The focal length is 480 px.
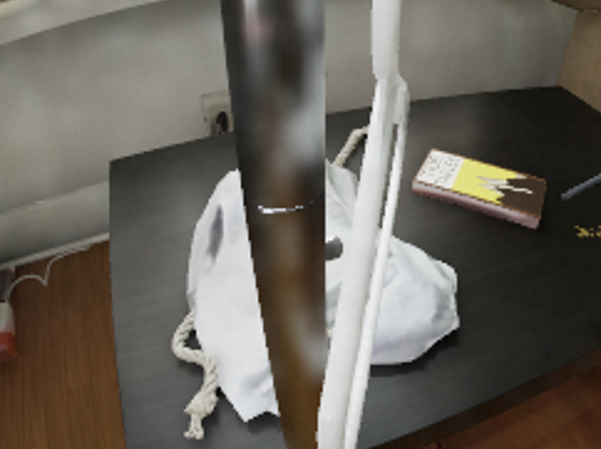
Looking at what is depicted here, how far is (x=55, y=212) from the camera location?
1185 mm

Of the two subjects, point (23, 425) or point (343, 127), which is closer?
point (343, 127)

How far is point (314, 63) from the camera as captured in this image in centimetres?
11.2

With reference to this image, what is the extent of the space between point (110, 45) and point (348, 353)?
1.106 meters

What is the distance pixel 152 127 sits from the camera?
118.3 centimetres

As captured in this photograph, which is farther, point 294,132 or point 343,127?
point 343,127

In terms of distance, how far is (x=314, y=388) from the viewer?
19.7cm

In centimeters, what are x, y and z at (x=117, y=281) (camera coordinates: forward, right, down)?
(52.5, -20.9, 6.2)

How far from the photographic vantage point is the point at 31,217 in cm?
116.4

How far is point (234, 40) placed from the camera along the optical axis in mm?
107

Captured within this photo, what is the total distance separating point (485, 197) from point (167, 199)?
0.416 meters

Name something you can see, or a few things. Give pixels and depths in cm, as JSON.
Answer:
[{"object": "book", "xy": [460, 182], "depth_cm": 60.7}, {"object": "thick twisted rope", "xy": [194, 355], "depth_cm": 42.7}]

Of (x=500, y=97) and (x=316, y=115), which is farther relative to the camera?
(x=500, y=97)

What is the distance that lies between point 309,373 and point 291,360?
0.012 meters

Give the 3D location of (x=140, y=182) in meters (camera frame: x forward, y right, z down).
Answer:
(0.675, -0.232, -0.063)

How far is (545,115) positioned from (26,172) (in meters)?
1.204

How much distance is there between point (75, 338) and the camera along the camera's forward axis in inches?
40.25

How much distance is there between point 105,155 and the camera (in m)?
1.181
